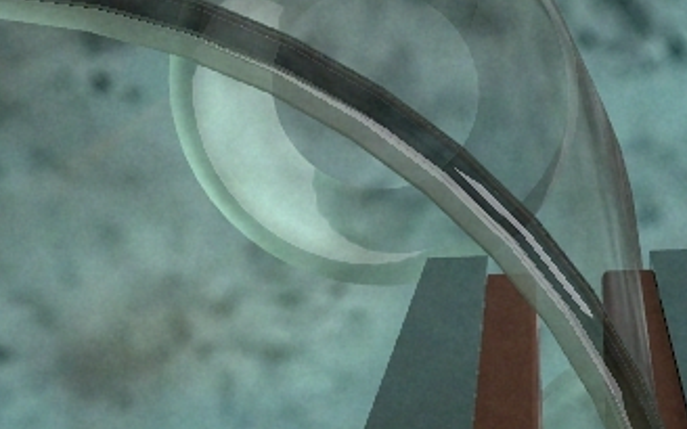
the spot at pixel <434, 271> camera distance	81 millimeters
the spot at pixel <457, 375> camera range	67 millimeters
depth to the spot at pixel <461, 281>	79 millimeters
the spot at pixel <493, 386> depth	67 millimeters
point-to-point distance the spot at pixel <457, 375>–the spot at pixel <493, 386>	2 millimeters
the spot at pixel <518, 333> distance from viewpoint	72 millimeters
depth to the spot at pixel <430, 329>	73 millimeters
